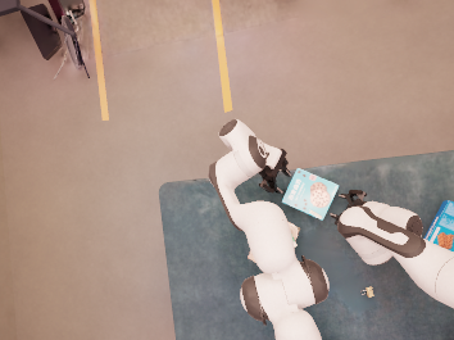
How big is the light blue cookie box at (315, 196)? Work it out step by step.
Actual span ≈ 15.3 cm
Edges: (289, 184), (330, 203)
Span in the image = √((330 − 289)² + (203 − 184)²) = 45 px
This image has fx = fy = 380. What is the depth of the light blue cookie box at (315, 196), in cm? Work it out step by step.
Depth = focal length × actual span ÷ span in the image = 380 × 15.3 ÷ 45 = 129.2 cm
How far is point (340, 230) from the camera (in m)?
1.01
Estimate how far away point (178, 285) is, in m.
1.45
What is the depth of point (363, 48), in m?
2.05
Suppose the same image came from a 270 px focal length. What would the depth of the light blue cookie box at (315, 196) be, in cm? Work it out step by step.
Depth = focal length × actual span ÷ span in the image = 270 × 15.3 ÷ 45 = 91.8 cm
